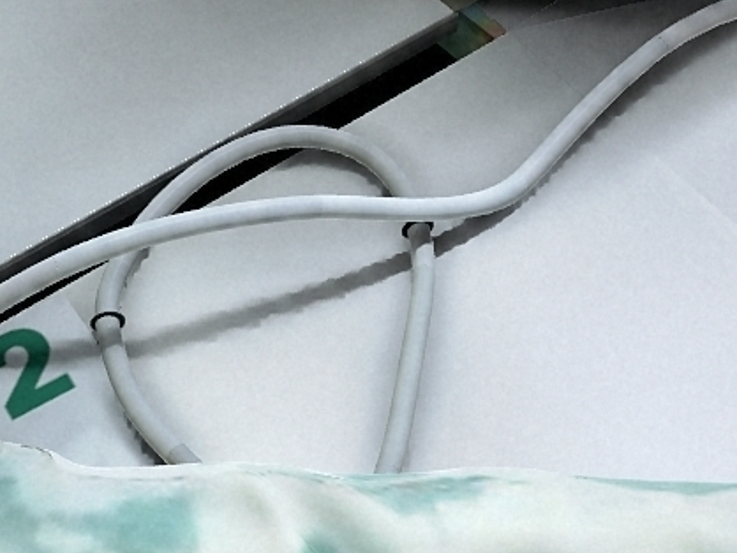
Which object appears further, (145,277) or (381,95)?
(381,95)

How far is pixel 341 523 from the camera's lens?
15.4 cm

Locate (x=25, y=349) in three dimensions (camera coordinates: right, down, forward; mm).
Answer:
(-103, 22, 475)

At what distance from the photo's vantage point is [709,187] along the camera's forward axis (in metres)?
0.531

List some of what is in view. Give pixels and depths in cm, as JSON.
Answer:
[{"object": "white cable", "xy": [170, 198], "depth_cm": 50.8}]

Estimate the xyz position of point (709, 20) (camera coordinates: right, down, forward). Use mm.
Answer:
(121, -91, 564)

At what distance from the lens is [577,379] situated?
0.479m

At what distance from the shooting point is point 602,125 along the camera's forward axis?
54.8cm

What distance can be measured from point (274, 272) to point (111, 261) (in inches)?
2.00

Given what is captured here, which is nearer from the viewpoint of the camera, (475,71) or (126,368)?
(126,368)

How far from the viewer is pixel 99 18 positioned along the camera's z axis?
57.6 cm

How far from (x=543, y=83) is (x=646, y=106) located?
3.7 centimetres

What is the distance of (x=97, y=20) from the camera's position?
0.575 m

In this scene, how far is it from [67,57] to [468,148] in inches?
5.75

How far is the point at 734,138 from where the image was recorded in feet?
1.790

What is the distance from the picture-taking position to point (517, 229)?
1.696 feet

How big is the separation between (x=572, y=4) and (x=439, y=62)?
142mm

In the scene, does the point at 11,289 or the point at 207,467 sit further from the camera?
the point at 11,289
